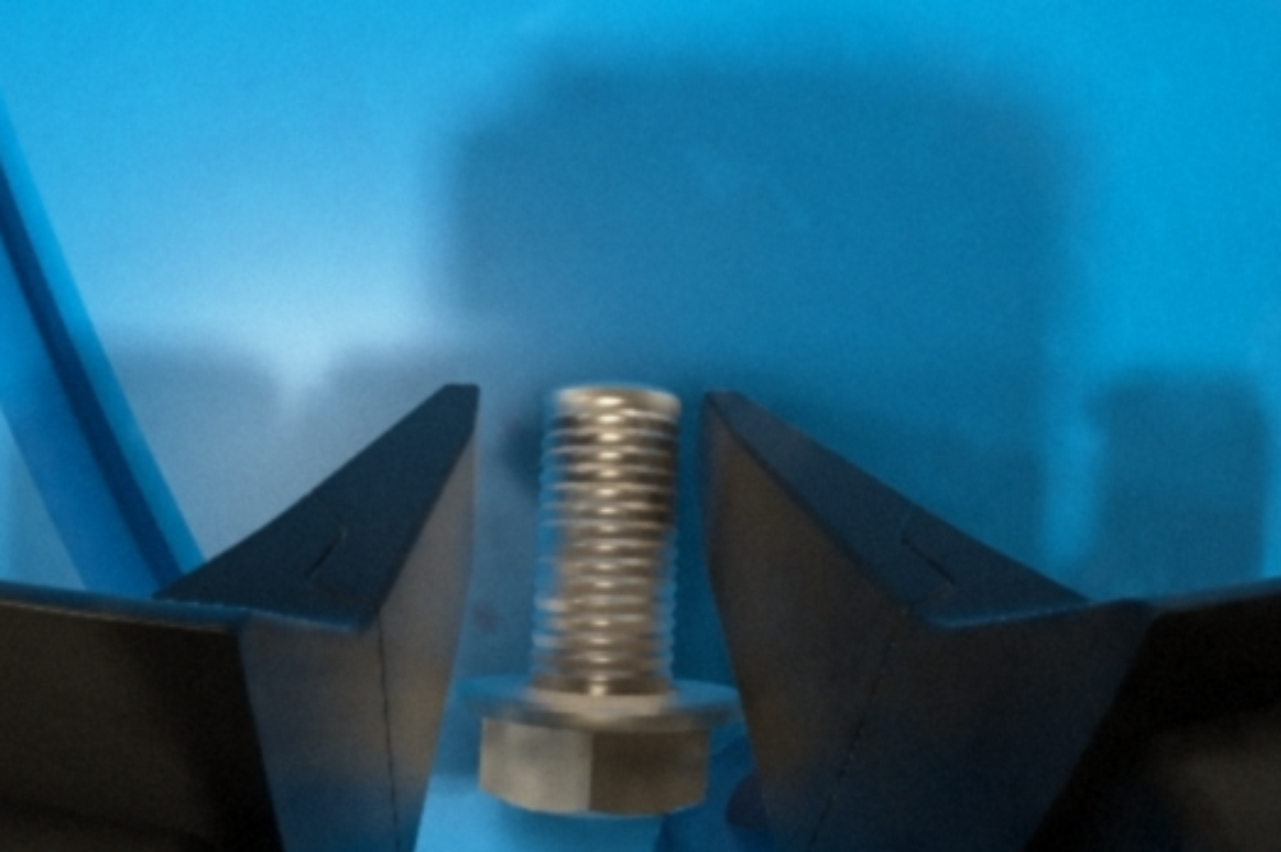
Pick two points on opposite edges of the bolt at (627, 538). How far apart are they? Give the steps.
Actual size ≈ 1.5 cm
Edges: (539, 534), (675, 541)
Size in pixels = √((675 - 539)² + (541 - 534)²) = 136 px
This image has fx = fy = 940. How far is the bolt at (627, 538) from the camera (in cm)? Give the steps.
Depth = focal length · actual size / size in pixels = 940 · 1.5 / 136 = 10.4 cm
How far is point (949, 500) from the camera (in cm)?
11.5
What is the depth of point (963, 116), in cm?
11.8
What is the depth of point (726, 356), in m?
0.116
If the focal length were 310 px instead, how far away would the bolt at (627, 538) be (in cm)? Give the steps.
Depth = focal length · actual size / size in pixels = 310 · 1.5 / 136 = 3.4 cm
